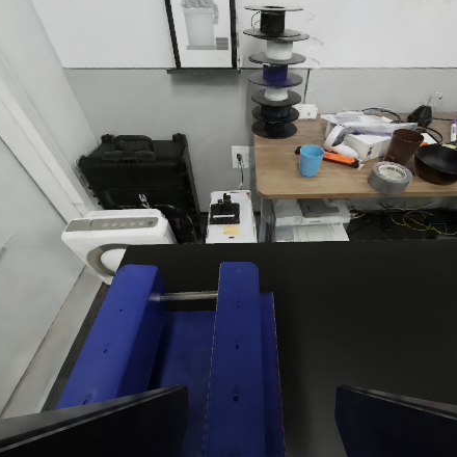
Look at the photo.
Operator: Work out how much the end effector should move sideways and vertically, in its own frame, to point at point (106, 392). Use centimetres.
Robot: left: 7.1 / down: 3.4
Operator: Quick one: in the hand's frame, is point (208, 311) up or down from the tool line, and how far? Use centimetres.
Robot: down: 6.0
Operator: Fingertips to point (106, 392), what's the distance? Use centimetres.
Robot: 8.6
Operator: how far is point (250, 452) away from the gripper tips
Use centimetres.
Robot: 4.8
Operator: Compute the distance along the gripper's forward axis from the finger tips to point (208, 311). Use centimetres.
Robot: 13.8
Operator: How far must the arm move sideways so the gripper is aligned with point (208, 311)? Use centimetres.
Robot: left: 4.3
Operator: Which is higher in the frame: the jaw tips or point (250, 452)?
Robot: the jaw tips
